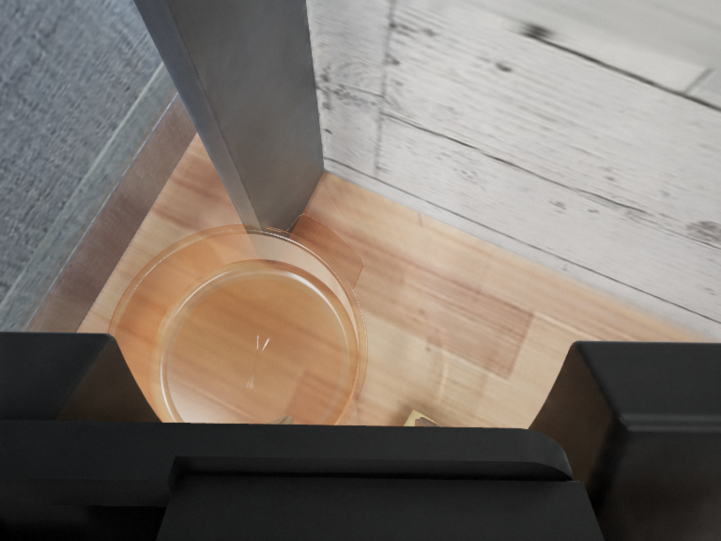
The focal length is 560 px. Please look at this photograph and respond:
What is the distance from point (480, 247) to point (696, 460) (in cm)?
19.1

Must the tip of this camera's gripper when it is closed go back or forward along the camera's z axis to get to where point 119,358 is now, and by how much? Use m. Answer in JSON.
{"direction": "back", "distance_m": 0.107}

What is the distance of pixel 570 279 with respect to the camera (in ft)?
0.76

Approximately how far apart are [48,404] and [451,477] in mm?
32

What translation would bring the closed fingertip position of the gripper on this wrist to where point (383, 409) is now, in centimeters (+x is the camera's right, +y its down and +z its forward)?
(1.1, 0.9, 5.6)

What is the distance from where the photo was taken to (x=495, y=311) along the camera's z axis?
0.23m

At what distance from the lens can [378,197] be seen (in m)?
0.24

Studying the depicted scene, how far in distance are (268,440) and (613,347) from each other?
0.105 feet

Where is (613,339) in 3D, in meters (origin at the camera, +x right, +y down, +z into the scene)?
(0.102, 0.028, 0.224)

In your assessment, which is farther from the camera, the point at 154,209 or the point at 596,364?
the point at 154,209

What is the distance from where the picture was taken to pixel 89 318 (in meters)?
0.23

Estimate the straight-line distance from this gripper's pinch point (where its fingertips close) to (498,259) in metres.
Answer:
0.11

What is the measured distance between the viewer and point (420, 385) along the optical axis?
219mm

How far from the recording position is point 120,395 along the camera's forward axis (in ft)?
0.18

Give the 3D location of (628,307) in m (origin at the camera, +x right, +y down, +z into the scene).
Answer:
(0.110, 0.015, 0.228)

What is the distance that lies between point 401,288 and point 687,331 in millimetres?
117

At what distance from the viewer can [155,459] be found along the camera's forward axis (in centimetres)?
3.9

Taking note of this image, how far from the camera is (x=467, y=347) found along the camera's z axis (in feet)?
0.73

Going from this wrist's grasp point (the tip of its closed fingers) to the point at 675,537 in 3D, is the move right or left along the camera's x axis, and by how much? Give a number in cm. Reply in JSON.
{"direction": "right", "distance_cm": 3.1}

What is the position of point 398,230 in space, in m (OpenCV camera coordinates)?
(0.016, -0.017, 0.236)

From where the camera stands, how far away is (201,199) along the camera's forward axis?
0.24m

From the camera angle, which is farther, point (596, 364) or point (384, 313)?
point (384, 313)

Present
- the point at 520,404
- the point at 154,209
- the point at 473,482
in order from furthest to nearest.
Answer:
the point at 154,209 → the point at 520,404 → the point at 473,482

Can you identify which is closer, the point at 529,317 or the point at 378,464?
the point at 378,464

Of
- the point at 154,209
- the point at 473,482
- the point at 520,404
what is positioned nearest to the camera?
the point at 473,482

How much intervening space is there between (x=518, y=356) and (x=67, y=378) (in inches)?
7.79

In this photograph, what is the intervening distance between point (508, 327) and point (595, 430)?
18.2cm
